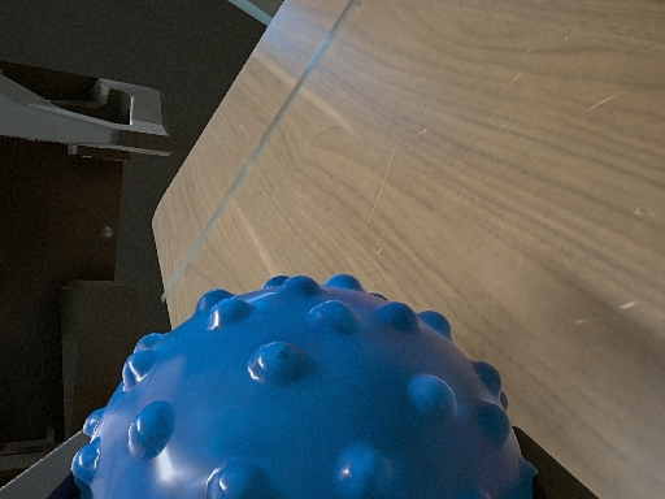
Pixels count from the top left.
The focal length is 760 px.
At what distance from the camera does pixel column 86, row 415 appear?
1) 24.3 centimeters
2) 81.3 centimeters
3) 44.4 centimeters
1

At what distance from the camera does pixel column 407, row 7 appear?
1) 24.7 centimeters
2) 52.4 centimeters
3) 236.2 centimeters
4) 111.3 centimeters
2

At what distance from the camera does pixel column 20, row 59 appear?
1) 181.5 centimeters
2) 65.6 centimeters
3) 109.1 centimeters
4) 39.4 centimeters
1

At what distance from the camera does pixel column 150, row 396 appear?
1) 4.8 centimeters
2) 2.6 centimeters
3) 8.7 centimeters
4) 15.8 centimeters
3

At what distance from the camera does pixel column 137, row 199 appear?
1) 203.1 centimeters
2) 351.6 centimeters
1

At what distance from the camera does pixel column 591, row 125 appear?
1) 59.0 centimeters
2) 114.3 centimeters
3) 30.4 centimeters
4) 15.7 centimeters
3

